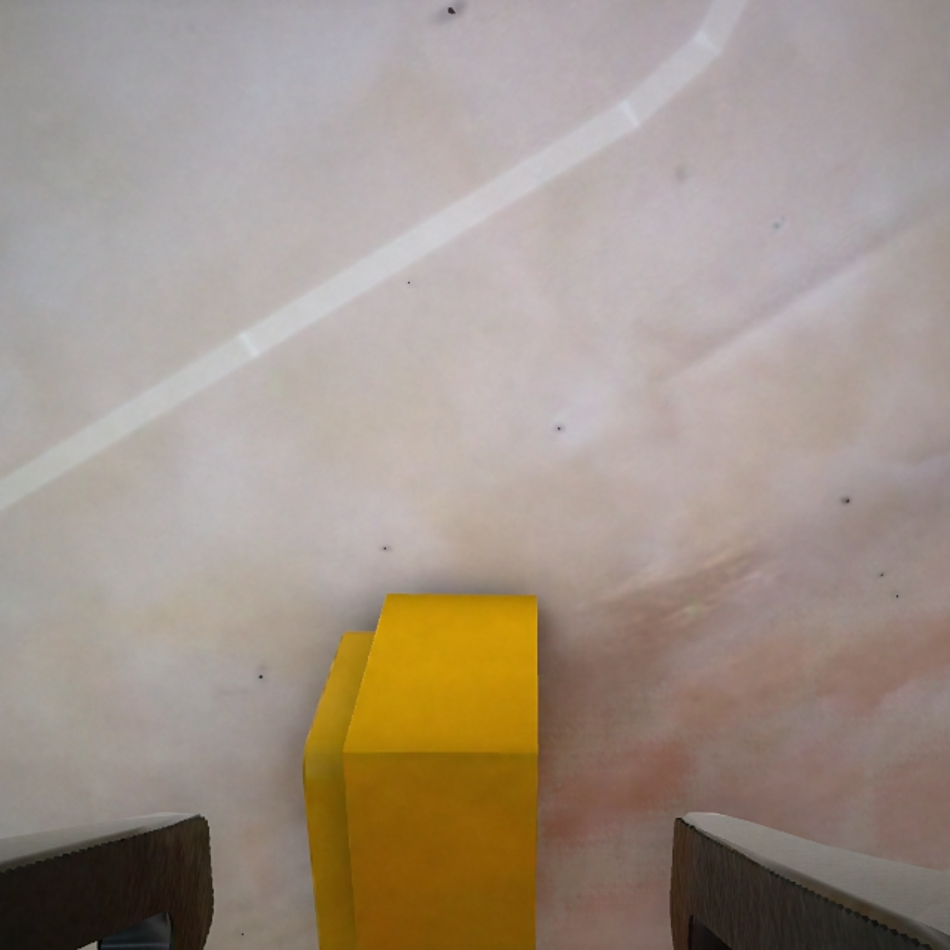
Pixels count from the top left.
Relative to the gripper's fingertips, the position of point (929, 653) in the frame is higher.
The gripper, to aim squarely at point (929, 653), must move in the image up.
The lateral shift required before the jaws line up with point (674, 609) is 2.9 cm right.
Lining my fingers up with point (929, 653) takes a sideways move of 6.3 cm right.
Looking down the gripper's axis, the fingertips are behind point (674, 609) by 1.6 cm.
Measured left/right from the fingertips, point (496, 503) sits 0.6 cm right.
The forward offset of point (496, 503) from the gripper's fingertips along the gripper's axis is 1.3 cm.
